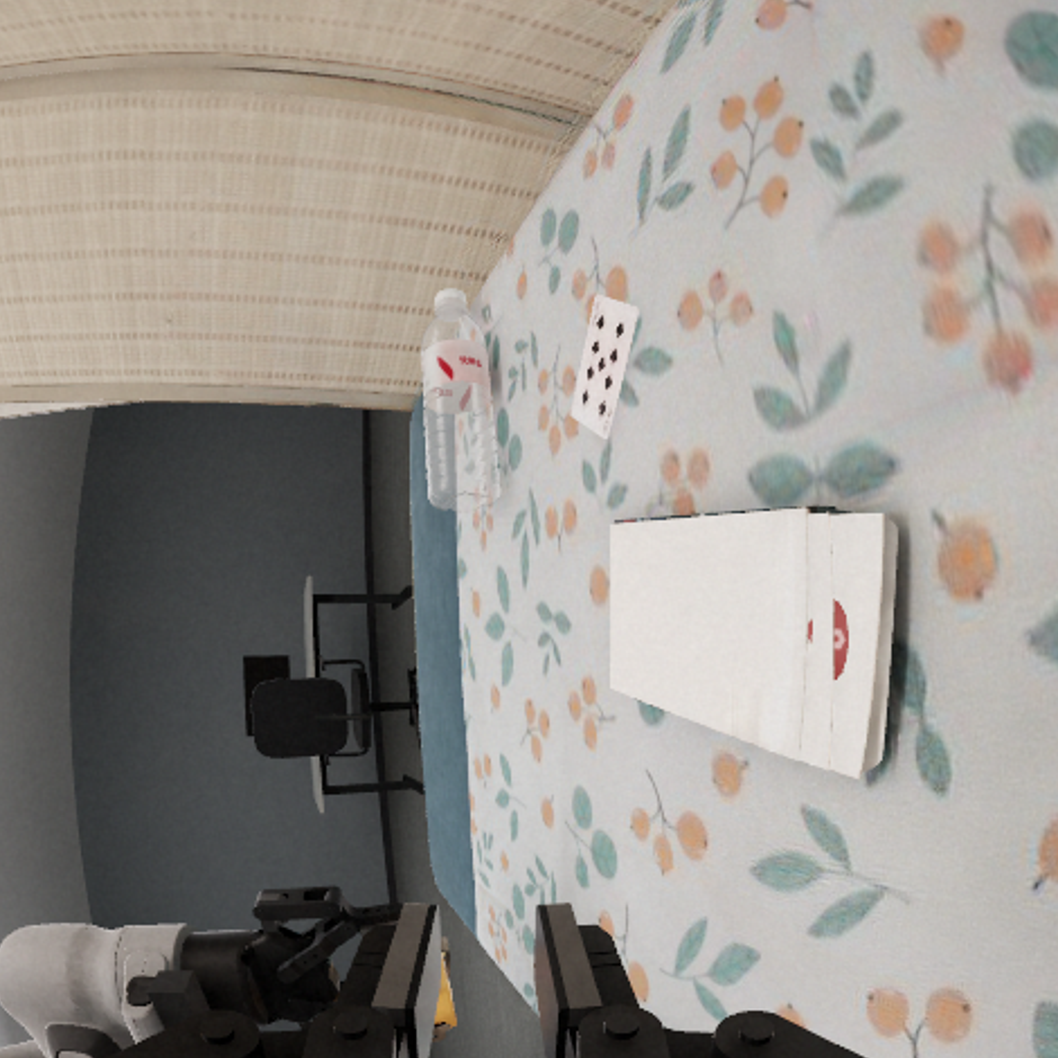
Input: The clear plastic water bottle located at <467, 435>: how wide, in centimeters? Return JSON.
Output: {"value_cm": 6.1}
